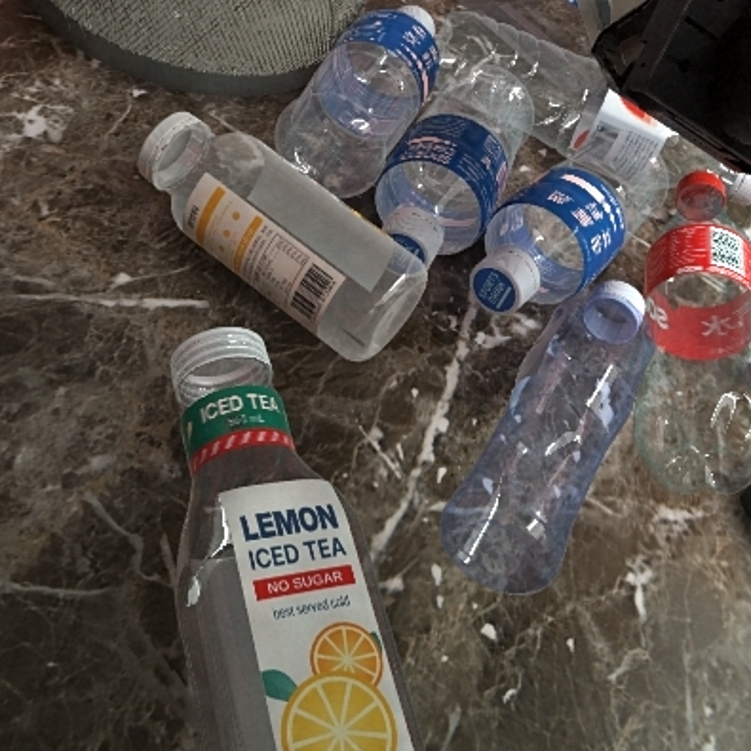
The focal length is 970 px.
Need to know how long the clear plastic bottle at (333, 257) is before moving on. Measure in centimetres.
14.4
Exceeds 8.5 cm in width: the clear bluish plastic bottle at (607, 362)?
No
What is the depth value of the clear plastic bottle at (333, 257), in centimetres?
43.8
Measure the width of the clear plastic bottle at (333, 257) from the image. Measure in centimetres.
5.8
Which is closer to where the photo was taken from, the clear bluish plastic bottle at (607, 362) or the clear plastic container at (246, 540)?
clear plastic container
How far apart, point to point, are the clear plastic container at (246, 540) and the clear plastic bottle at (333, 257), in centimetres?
15.2
